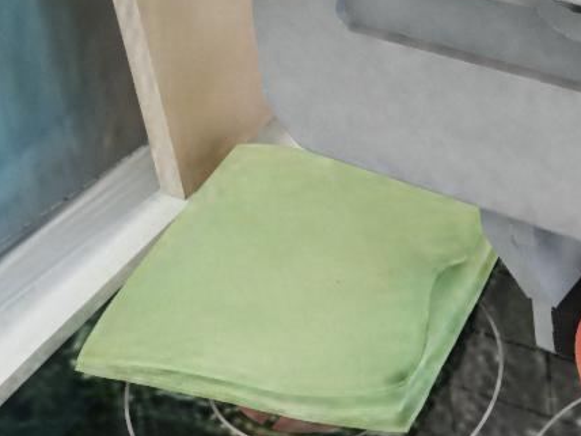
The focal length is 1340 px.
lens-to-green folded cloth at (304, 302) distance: 38 centimetres
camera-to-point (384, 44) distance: 27 centimetres
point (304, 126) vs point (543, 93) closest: point (543, 93)
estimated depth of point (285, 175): 44 centimetres
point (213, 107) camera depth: 46 centimetres
